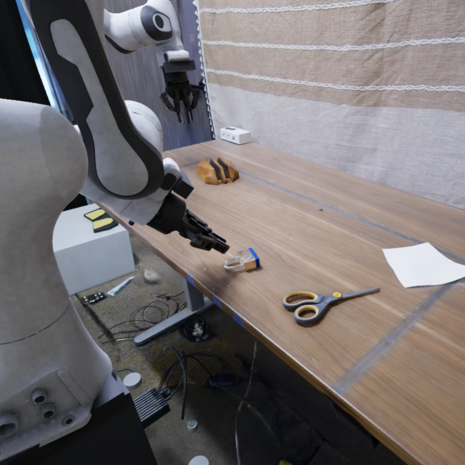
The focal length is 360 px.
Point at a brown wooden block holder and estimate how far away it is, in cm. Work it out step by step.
Pixel: (225, 173)
Edges: (197, 174), (236, 168)
Span in the image = √((236 - 197)² + (174 - 168)²) = 39 px
Real span ≈ 14.0 cm
Distance from the camera = focal length × real span / span in the image = 360 × 14.0 / 39 = 129.2 cm
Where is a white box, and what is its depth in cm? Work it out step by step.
Pixel: (228, 135)
Edges: (220, 131), (251, 140)
Span in the image = √((251 - 220)² + (140 - 131)²) = 32 px
Real span ≈ 15.4 cm
Distance from the camera = focal length × real span / span in the image = 360 × 15.4 / 32 = 173.2 cm
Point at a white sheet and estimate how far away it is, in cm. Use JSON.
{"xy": [413, 272], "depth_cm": 78.0}
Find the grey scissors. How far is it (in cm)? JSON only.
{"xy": [314, 303], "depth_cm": 69.4}
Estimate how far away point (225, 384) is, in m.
1.56
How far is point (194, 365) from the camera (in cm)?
167.0
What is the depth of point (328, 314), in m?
0.68
